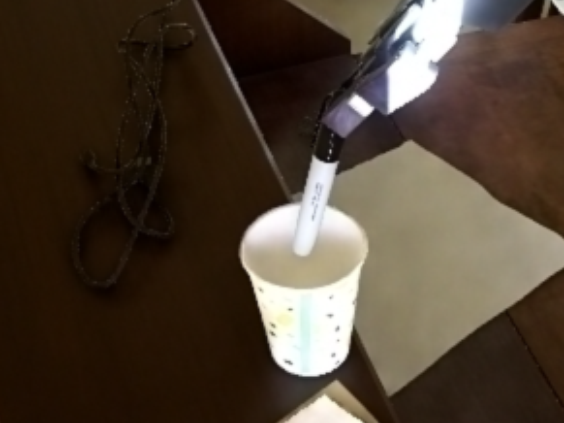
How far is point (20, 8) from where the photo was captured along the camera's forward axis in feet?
4.634

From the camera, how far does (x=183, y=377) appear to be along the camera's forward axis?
1070 millimetres

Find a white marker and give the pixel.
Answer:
(307, 214)

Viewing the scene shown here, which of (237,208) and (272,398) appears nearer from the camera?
(272,398)

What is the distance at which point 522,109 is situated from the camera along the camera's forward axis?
1.677 m

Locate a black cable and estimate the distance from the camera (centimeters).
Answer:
(150, 181), 121.0 centimeters

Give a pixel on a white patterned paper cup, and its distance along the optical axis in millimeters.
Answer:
(318,284), 1086 millimeters

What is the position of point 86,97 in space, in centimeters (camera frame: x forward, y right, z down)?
(130.9, -18.0, -10.5)

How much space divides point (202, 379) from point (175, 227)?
0.163 m

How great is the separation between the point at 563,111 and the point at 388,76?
86.2cm

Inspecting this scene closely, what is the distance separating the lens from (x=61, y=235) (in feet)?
3.877

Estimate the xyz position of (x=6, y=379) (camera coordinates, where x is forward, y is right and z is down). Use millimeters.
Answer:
(1076, -203, 123)

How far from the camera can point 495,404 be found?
1357 mm

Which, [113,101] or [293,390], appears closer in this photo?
[293,390]

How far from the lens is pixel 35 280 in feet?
3.762

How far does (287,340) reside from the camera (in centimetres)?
103.4

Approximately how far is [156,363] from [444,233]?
52.6 cm

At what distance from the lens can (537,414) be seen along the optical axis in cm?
134.7

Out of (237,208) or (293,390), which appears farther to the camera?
(237,208)

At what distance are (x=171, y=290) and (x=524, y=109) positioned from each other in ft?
2.257
